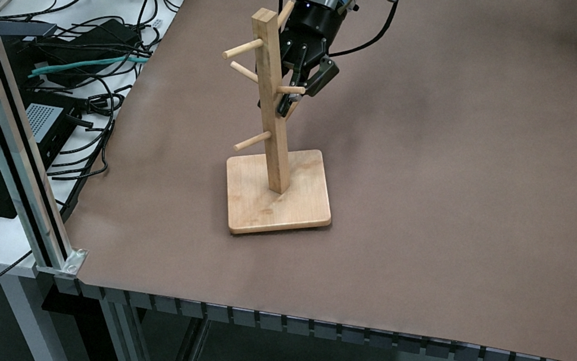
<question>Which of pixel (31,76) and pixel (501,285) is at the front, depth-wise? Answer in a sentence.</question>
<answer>Pretty sure it's pixel (501,285).</answer>
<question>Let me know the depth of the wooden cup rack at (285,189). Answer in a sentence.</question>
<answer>It's roughly 1.32 m from the lens.</answer>
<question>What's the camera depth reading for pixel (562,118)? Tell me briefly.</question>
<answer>About 1.46 m.</answer>
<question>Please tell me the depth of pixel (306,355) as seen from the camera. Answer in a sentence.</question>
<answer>I'd estimate 2.00 m.</answer>
